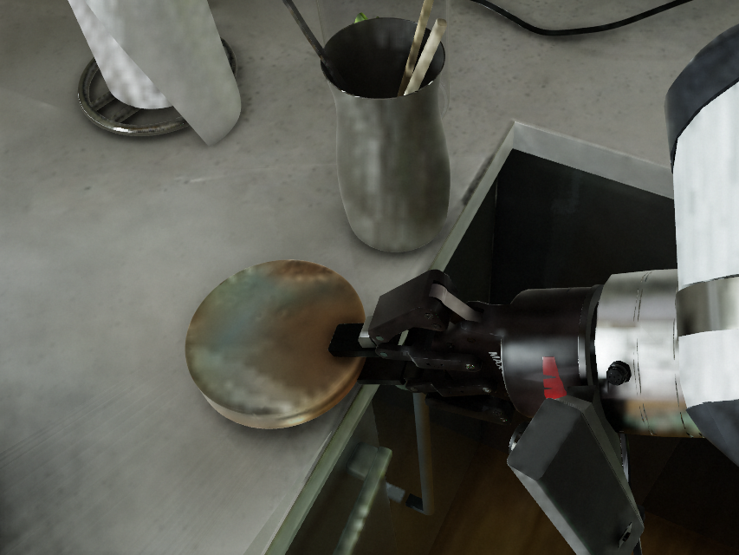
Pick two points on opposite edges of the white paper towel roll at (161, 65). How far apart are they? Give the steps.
True size ~ 11.0 cm
Edge pixels: (107, 85), (221, 44)
Size in pixels = sqrt((221 - 107)**2 + (85 - 44)**2) = 121 px
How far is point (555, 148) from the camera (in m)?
0.691
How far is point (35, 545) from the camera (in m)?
0.479
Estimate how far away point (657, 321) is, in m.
0.381
